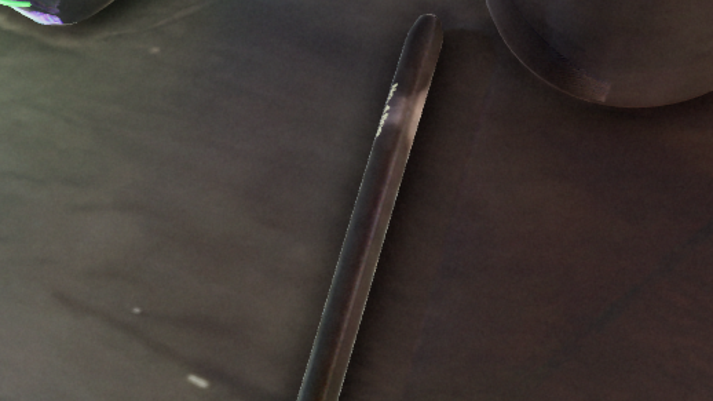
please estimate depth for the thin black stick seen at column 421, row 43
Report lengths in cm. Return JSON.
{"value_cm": 27.8}

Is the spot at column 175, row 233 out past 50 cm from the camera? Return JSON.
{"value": false}

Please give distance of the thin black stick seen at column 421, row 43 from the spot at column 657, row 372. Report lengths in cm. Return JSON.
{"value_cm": 9.6}

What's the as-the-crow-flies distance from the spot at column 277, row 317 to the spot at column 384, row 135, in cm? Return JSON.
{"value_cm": 5.2}

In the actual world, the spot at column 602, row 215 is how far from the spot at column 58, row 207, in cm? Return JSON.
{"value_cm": 13.9}

